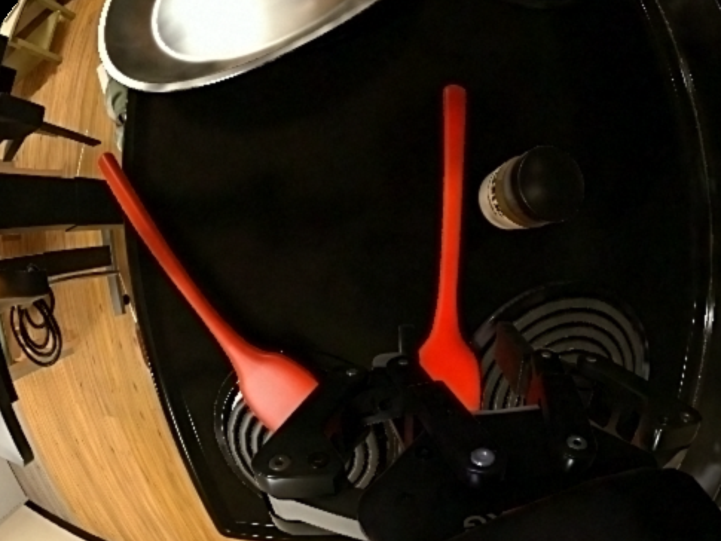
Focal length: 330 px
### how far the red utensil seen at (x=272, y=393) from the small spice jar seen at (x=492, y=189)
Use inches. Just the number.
8.3

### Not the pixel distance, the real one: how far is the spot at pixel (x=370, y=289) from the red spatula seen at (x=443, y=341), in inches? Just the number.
2.6

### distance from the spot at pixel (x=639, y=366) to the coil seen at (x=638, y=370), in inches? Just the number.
0.2

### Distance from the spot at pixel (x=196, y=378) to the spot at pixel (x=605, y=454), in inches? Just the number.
11.9

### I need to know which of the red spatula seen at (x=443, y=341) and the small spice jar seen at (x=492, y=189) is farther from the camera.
red spatula

